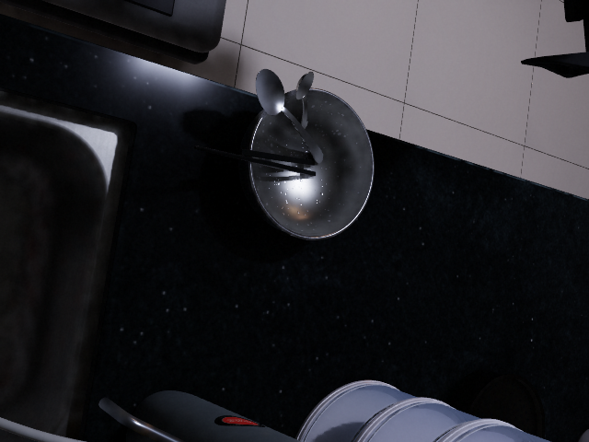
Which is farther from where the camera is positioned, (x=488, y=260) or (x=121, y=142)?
(x=488, y=260)

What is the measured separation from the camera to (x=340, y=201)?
849 millimetres

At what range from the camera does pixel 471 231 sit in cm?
103.7

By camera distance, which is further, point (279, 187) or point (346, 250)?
point (346, 250)

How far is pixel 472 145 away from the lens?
2.283m

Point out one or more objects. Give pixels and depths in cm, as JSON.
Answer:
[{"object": "black long handled utensil", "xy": [281, 167], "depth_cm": 78.1}, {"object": "spoon", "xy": [306, 87], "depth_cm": 77.2}, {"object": "large metal utensil", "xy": [271, 88], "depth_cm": 74.3}]

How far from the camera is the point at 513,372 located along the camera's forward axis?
3.587 feet

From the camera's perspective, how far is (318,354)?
2.885 ft

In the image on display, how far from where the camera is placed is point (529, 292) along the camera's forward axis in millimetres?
1115

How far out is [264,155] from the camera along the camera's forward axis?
751mm

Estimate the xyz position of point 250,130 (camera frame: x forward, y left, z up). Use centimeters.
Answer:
(75.9, 5.1, 10.5)

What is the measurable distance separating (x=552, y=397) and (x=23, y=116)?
3.162 ft

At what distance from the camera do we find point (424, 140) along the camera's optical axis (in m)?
2.160

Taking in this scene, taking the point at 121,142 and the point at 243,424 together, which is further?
the point at 121,142

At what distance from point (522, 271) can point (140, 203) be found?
26.47 inches

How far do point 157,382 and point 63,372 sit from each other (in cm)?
11.2

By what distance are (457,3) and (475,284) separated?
4.881ft

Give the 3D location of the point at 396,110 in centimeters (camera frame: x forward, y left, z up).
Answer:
(209.2, -32.4, 35.3)
